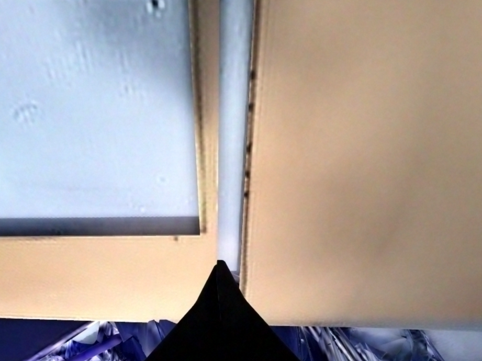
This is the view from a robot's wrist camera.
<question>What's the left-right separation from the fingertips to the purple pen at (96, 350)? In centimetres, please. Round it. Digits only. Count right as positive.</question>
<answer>-13</answer>
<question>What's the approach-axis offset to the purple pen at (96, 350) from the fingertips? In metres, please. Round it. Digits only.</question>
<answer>0.07</answer>
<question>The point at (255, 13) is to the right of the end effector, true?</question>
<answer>yes</answer>
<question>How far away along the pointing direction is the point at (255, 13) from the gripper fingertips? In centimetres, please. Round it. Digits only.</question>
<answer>8</answer>
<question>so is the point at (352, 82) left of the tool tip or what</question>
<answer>no</answer>
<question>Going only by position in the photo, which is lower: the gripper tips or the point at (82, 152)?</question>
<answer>the gripper tips</answer>
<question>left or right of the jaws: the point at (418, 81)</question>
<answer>right</answer>
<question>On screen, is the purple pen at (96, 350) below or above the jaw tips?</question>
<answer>below</answer>
